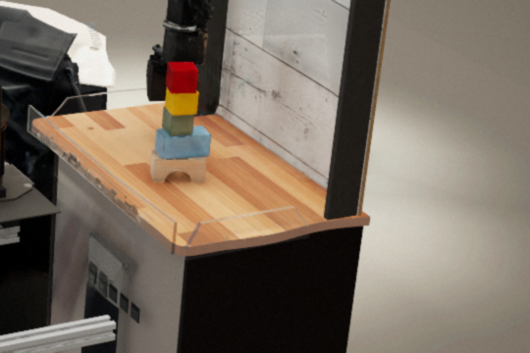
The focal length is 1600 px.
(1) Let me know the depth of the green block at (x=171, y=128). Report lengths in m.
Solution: Around 1.88 meters.
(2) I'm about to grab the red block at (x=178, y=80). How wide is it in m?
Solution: Around 0.04 meters.
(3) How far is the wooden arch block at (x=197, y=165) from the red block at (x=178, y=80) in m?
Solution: Around 0.11 meters.
